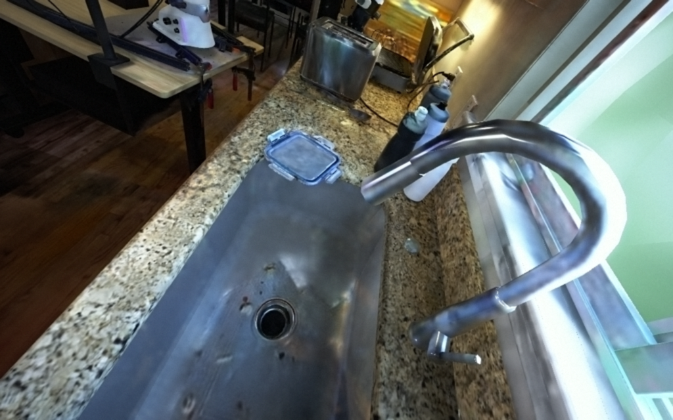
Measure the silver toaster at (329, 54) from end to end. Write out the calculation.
True size ≈ 25.9 cm
Endpoints: (305, 43), (370, 74)
Size in the image = √((370 − 305)² + (74 − 43)²) = 72 px
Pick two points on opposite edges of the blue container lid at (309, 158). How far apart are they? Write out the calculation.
True size ≈ 21.0 cm
Endpoints: (264, 152), (338, 163)
Size in the image = √((338 − 264)² + (163 − 152)²) = 75 px
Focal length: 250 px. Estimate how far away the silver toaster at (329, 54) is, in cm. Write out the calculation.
Distance from the camera = focal length × true size / size in the image = 250 × 25.9 / 72 = 89.9 cm
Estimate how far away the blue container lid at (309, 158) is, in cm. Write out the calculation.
Distance from the camera = focal length × true size / size in the image = 250 × 21.0 / 75 = 70.0 cm
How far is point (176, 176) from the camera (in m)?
1.619
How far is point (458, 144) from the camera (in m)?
0.229
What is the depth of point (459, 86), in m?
0.965
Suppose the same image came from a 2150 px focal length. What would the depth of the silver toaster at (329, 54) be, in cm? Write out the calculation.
Distance from the camera = focal length × true size / size in the image = 2150 × 25.9 / 72 = 773.4 cm
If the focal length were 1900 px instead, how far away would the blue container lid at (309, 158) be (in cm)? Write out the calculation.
Distance from the camera = focal length × true size / size in the image = 1900 × 21.0 / 75 = 532.0 cm
